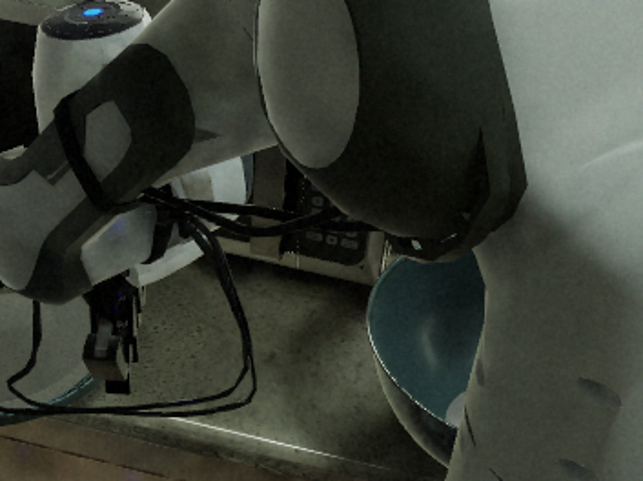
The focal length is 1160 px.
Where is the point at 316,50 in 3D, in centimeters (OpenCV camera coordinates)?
(-0.2, -5.8, 34.7)

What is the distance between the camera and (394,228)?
376 millimetres

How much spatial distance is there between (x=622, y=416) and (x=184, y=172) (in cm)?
29.2

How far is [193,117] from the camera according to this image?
21.40 inches

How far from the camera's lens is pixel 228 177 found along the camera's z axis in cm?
73.2

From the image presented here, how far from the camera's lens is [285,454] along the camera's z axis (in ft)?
3.519

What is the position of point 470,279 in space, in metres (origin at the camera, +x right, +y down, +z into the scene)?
(0.149, 0.039, 1.164)

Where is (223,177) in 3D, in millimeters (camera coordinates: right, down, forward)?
(-62, -40, 729)

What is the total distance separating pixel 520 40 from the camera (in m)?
0.344

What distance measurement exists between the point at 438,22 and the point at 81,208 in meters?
0.331

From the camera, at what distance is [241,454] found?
1.081m

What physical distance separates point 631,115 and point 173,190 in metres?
0.395

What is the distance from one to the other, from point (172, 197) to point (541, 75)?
0.913ft

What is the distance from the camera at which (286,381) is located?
3.740ft

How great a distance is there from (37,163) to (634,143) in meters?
0.369

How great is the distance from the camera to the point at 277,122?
37.8 cm

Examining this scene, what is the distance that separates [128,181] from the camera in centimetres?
57.9
